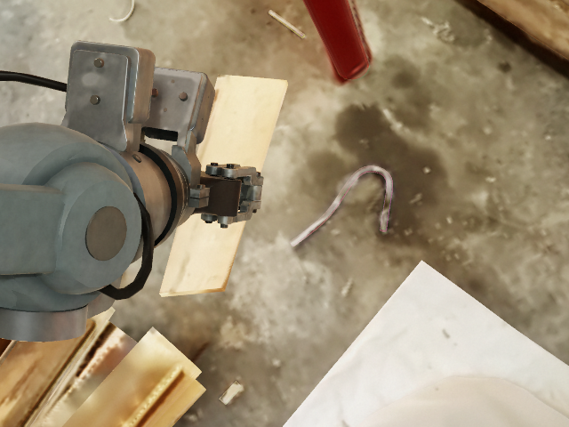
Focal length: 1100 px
i need the depth for point (542, 7)
A. 0.565 m B. 0.866 m C. 1.328 m
Answer: B
Find the distance between the thin bent strand seen at (386, 201) and the camera.
A. 0.858 m B. 0.508 m
Answer: A
Find the distance between the thin bent strand seen at (386, 201) and the wooden slat seen at (101, 317).
A. 0.025 m B. 0.112 m C. 0.236 m D. 0.053 m
Answer: C
What's the distance to point (392, 299) from the camera position?
A. 1.613 m B. 0.828 m
Answer: B
I need to know which of point (219, 150) and point (56, 199) is farther from the camera.
A. point (56, 199) B. point (219, 150)
Answer: B
How distant is point (56, 199) from point (392, 299)?
A. 0.786 m B. 0.187 m C. 0.384 m
Answer: C
Which one is more in the foreground, point (141, 91) or the wooden slat seen at (101, 317)?
A. the wooden slat seen at (101, 317) B. point (141, 91)
Answer: B
Depth of point (258, 89) from the viewer?
A. 1.525 m B. 0.865 m
Answer: B
